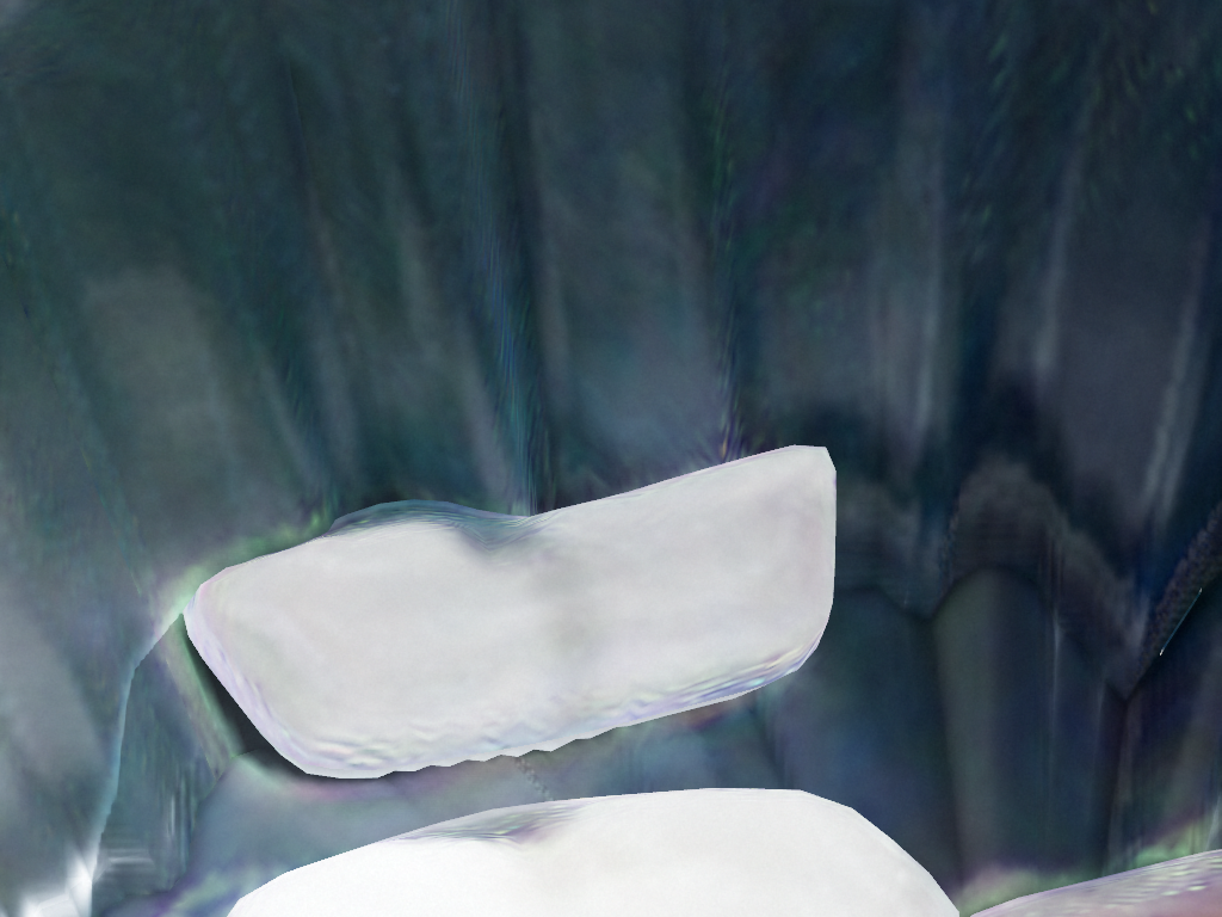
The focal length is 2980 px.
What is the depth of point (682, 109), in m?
0.368
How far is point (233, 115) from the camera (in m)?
0.348
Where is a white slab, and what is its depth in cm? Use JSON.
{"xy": [624, 578], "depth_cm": 33.8}
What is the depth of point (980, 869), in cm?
36.9
